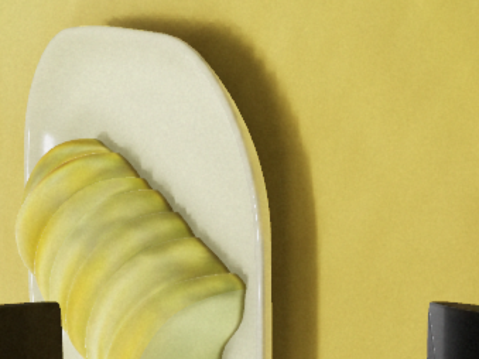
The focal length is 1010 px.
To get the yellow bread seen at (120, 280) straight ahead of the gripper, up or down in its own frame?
Down
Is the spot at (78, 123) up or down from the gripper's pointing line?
Down
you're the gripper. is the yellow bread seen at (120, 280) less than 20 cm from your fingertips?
Yes
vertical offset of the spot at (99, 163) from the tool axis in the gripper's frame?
Down 1.8 cm
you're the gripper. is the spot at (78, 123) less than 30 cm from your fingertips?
Yes
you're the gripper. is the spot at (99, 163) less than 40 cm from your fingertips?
Yes
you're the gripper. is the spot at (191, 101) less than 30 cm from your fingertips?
Yes
